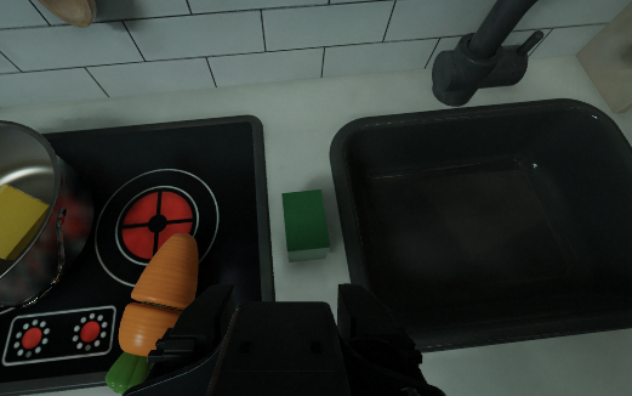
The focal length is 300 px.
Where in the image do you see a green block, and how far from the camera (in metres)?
(309, 203), 0.196 metres

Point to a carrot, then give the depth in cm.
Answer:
[178, 258], 18.1 cm

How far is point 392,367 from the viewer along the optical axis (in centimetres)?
10.5

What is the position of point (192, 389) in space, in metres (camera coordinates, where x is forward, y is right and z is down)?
(0.090, -0.037, 0.057)

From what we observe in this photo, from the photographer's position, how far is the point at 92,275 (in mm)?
202

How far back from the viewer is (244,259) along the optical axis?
212 mm

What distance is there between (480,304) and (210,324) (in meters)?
0.232

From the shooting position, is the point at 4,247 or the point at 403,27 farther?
the point at 403,27

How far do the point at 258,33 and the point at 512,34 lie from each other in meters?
0.216

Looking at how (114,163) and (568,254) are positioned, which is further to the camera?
(568,254)

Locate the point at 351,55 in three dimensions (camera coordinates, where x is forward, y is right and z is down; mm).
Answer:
(262, 29, -124)

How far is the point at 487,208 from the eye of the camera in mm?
309

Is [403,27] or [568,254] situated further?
[568,254]

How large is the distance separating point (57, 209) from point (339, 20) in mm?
230

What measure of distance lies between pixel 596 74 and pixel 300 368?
0.370 metres

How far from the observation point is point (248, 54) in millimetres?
243

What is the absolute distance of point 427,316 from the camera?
241 millimetres

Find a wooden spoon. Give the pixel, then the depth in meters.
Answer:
(68, 1), 0.164 meters

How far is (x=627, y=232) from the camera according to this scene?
10.35 inches

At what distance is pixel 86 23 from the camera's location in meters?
0.174
